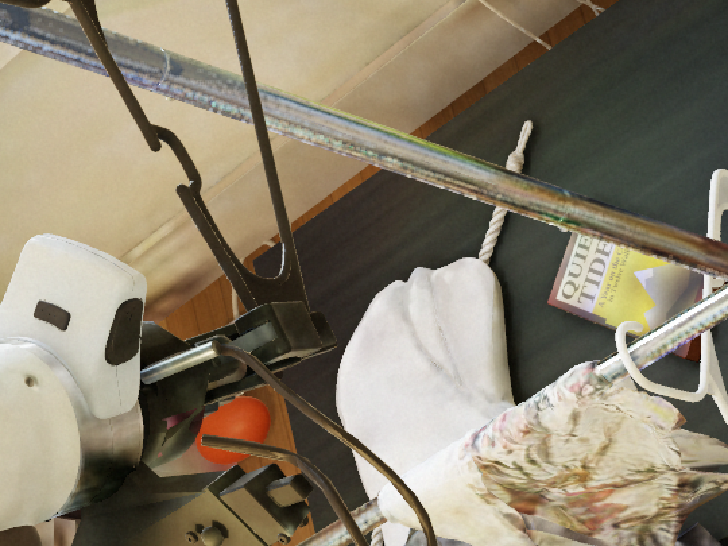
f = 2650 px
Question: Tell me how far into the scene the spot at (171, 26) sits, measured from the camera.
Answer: That's 10.3 ft.

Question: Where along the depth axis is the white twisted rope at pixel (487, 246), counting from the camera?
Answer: Depth: 8.7 ft.

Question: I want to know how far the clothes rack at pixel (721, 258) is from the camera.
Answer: 6.1 ft from the camera.

